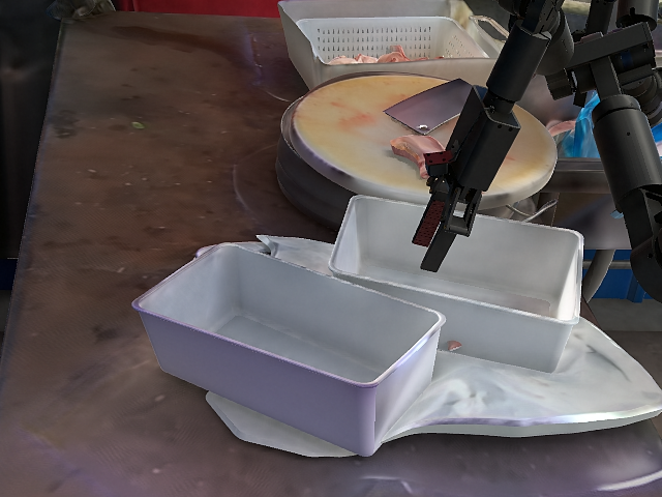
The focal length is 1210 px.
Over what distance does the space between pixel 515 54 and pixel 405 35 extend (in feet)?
3.25

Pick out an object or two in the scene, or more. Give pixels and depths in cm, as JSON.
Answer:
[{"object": "white plastic bag", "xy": [600, 399], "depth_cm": 145.5}, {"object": "steel cleaver", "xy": [449, 106], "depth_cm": 198.4}, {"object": "empty white plastic tub", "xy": [254, 351], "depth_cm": 136.1}]

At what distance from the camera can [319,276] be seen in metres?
1.54

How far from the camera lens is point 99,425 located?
1.41 meters

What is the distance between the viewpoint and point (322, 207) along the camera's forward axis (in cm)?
182.6

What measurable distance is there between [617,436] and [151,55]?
1.25m

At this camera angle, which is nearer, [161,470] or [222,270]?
[161,470]

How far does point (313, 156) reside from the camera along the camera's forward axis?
1.79 meters

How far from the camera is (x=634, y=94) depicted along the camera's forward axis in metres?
2.10

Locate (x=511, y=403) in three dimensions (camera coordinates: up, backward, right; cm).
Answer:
(-18.3, -142.7, 21.4)

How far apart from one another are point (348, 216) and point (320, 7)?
0.79 metres

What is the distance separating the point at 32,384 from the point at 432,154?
0.56 metres

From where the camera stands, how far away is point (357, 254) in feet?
5.66

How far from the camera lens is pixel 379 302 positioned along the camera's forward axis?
4.936ft

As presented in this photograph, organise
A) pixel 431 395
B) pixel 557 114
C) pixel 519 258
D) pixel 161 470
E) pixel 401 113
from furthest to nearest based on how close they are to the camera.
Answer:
pixel 557 114, pixel 401 113, pixel 519 258, pixel 431 395, pixel 161 470

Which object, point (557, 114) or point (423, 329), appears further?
point (557, 114)

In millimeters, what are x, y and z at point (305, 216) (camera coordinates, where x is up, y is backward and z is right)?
(49, -1861, -39)

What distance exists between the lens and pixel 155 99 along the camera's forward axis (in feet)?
7.08
